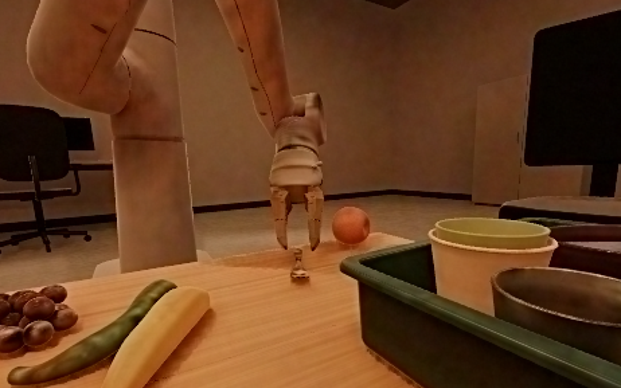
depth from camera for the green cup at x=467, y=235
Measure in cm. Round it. roughly 23 centimeters
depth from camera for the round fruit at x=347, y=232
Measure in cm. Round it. roughly 56 centimeters
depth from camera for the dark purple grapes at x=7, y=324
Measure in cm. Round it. roughly 28 centimeters
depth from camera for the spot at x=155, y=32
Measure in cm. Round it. roughly 67 centimeters
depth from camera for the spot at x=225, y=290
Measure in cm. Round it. roughly 39 centimeters
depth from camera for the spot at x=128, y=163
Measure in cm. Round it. roughly 67 centimeters
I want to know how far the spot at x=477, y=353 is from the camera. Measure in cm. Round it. roughly 16 centimeters
